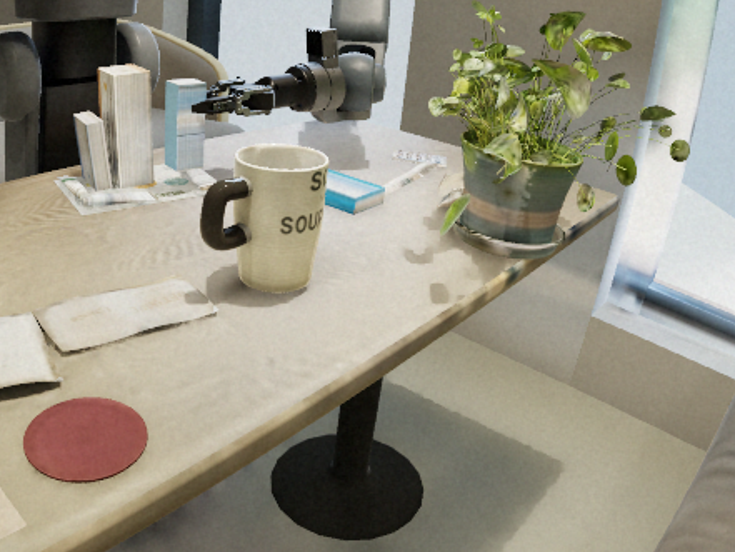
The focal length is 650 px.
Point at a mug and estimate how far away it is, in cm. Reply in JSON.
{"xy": [295, 194], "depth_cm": 58.5}
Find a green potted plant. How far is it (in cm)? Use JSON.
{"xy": [514, 210], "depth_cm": 74.8}
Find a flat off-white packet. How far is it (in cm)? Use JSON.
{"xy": [134, 314], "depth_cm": 56.3}
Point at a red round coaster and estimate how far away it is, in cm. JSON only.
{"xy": [102, 441], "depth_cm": 41.6}
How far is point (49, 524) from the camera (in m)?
0.346
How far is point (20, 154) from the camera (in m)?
0.961
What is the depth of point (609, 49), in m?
0.644
